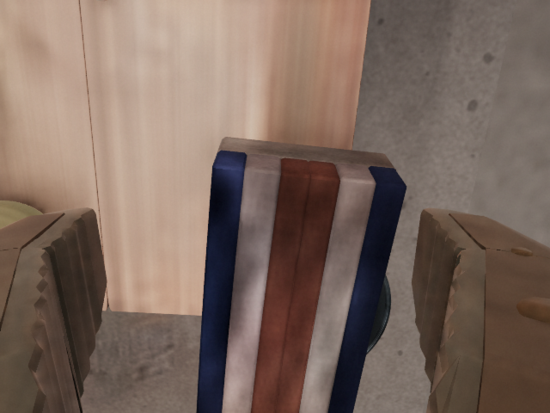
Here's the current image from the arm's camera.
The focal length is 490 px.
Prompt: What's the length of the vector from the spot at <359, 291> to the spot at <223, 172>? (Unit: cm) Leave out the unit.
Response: 5.8

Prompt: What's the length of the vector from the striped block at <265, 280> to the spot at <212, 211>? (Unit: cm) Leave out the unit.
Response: 2.9

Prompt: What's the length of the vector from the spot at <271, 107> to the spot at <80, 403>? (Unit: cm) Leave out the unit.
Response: 20.4

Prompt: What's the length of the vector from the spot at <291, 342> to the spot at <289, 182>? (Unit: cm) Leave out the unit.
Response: 5.8

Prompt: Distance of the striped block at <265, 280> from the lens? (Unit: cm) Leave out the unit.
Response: 15.4

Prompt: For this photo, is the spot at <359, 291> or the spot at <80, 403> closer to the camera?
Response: spot at <80, 403>

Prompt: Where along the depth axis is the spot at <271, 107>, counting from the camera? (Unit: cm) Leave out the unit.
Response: 27.0

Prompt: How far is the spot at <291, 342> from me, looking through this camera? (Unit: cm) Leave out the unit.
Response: 16.3

